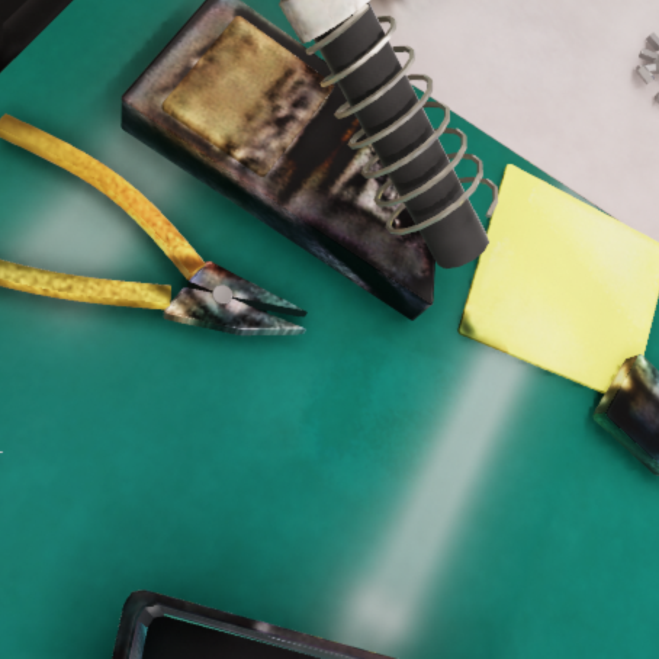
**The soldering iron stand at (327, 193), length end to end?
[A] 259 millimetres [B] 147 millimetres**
[B] 147 millimetres

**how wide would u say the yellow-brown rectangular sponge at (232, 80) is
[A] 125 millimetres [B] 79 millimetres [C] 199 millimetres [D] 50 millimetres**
[D] 50 millimetres

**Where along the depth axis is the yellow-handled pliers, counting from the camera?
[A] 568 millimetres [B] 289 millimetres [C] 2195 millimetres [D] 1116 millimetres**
[B] 289 millimetres

